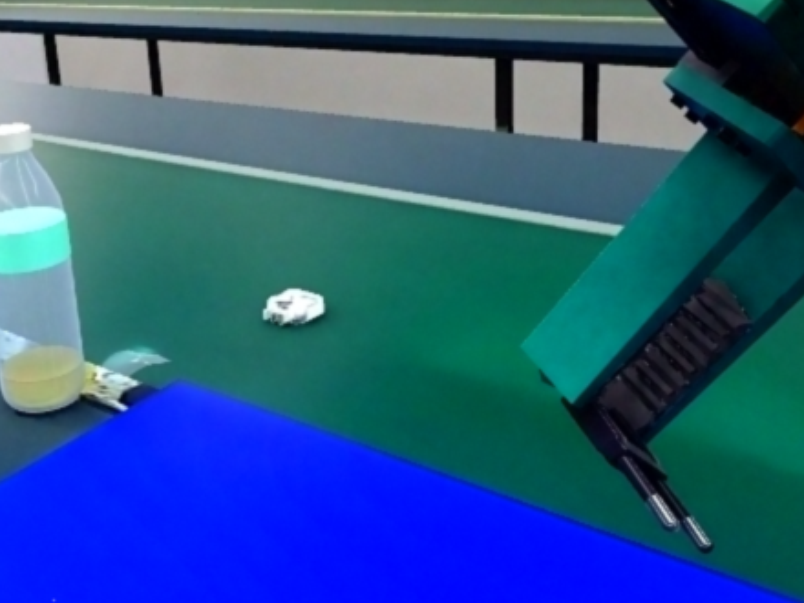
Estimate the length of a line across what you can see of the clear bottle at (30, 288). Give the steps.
True size ≈ 18.5 cm
Edges: (10, 153), (49, 411)
Size in pixels = √((49 - 10)² + (411 - 153)²) = 261 px
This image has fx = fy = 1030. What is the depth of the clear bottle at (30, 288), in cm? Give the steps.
Depth = focal length · true size / size in pixels = 1030 · 18.5 / 261 = 73.0 cm
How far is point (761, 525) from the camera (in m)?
0.554
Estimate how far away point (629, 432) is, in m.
0.275
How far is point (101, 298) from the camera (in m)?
0.944
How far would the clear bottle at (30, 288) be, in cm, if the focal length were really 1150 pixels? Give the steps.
Depth = focal length · true size / size in pixels = 1150 · 18.5 / 261 = 81.5 cm
